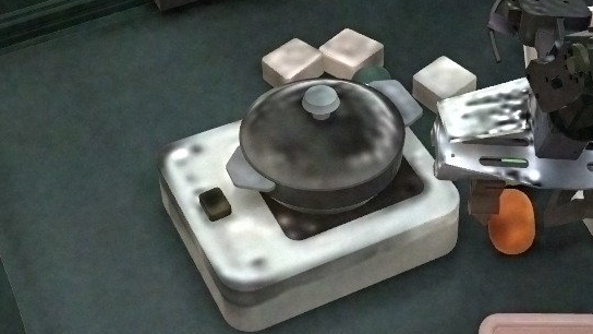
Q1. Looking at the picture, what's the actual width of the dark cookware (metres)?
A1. About 0.113 metres

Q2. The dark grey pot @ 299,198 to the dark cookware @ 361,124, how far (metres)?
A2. About 0.068 metres

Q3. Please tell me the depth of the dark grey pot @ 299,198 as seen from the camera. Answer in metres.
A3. About 0.802 metres

